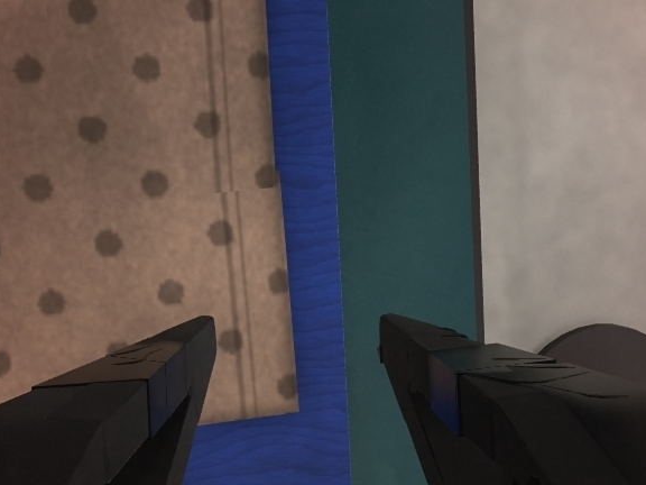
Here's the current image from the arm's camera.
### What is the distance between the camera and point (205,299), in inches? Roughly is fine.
8 inches

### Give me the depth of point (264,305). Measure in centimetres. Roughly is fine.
22 centimetres

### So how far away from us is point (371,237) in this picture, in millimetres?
320 millimetres

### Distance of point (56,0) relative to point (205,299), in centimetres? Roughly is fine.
10 centimetres

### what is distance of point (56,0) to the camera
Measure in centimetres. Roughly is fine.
19 centimetres

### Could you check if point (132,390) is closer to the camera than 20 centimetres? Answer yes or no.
Yes

